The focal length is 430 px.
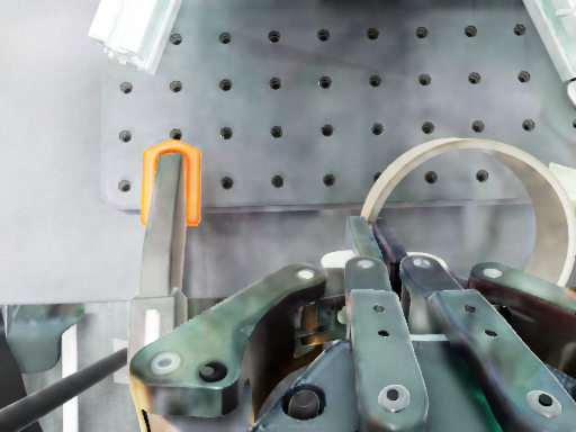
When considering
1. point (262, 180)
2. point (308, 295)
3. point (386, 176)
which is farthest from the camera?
point (262, 180)

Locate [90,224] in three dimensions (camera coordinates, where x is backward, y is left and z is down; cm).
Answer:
(-22.4, 10.3, 0.4)

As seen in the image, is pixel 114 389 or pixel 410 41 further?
pixel 114 389

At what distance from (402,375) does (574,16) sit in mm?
204

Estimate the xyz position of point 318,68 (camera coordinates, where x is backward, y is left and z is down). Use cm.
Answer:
(-22.1, -1.6, -7.6)

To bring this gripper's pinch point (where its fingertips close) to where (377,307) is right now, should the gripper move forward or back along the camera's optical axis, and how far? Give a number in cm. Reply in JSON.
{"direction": "back", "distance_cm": 7.3}

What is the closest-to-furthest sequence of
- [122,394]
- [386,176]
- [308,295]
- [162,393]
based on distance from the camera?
[162,393]
[308,295]
[386,176]
[122,394]

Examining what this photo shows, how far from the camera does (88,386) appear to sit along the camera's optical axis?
804 millimetres

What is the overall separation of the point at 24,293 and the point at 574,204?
0.256 meters

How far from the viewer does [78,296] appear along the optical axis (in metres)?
0.220

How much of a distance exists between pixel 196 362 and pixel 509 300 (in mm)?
81

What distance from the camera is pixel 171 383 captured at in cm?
8.0

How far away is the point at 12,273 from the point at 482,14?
0.911 ft

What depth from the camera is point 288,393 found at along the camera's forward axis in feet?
0.283

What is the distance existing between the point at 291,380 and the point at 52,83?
36.74 inches

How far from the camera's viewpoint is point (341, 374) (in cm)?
8.8

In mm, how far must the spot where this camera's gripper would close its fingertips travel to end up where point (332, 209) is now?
55

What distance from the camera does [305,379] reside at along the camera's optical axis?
88 millimetres

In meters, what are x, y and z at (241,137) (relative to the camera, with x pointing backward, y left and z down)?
(-0.217, 0.024, -0.039)

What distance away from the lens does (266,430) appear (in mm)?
76

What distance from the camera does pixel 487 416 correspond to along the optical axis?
0.254 ft

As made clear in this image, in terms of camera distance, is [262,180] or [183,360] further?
[262,180]

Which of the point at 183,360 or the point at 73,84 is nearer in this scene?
the point at 183,360

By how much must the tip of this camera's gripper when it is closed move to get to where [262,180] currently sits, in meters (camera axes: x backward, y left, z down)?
(-0.042, 0.043, -0.027)

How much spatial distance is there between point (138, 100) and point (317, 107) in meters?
0.091

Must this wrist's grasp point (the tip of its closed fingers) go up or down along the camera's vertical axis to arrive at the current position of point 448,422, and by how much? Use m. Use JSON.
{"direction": "down", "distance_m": 0.027}

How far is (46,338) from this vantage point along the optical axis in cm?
90.1
